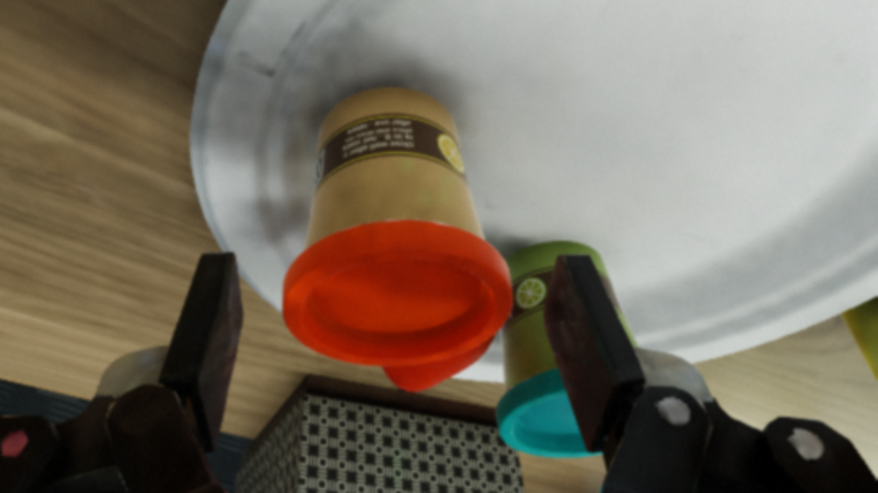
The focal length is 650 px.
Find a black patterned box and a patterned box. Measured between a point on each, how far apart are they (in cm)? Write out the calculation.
Black patterned box: pixel (461, 409), depth ~ 31.1 cm
Patterned box: pixel (426, 485), depth ~ 27.7 cm
Difference across the image ~ 3.0 cm
Depth difference = 31.1 - 27.7 = 3.4 cm
Total distance = sqrt(difference across the image**2 + depth difference**2) = sqrt(3.0**2 + 3.4**2) = 4.5 cm
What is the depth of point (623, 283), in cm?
23.4
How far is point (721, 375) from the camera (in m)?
0.29
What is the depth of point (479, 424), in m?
0.31
